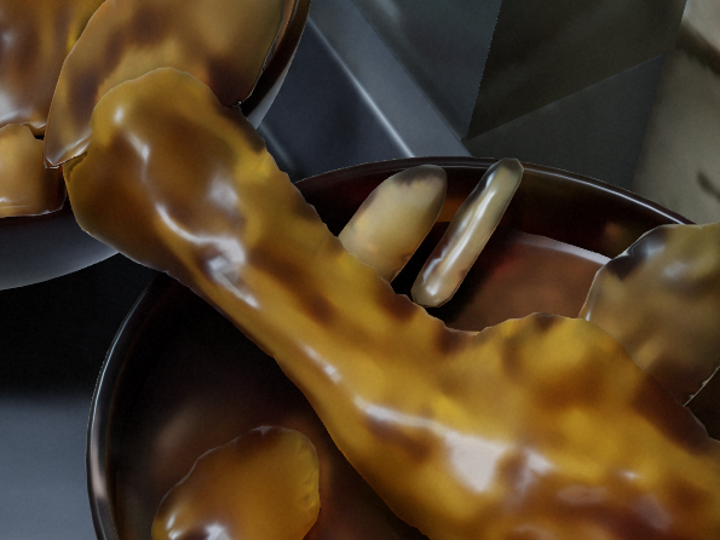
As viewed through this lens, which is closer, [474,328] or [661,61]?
[474,328]

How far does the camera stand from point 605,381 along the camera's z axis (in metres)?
0.454

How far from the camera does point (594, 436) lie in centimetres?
44.7

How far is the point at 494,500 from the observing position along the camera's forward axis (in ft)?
1.454

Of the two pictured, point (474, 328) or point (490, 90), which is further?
point (490, 90)

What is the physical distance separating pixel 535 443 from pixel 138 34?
8.7 centimetres

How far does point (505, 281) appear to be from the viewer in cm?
49.4

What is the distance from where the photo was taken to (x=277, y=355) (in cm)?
45.6

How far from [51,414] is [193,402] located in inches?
2.08

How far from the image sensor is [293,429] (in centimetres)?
47.5

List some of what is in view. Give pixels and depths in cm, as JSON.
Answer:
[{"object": "chicken drumstick", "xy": [485, 435], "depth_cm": 44.6}]

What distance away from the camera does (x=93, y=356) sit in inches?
20.85

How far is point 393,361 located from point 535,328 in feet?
0.065

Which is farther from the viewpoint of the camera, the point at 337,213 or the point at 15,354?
the point at 15,354

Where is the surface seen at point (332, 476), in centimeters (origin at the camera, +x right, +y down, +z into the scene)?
(-0.4, 2.9, 47.0)

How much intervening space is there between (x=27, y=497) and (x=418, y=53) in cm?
10.9

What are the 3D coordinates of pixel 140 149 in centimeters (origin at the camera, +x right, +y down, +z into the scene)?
(-3.0, -1.6, 46.0)

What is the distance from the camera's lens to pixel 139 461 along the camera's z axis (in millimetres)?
468
